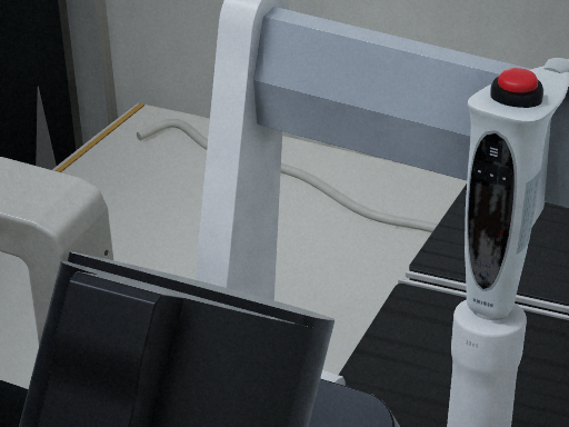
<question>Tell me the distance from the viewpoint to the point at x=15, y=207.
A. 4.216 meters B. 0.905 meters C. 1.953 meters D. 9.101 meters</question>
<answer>B.</answer>
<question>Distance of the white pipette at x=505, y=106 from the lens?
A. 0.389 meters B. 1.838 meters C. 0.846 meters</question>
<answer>C.</answer>
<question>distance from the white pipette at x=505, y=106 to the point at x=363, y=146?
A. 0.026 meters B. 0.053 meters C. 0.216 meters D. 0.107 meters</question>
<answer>D.</answer>
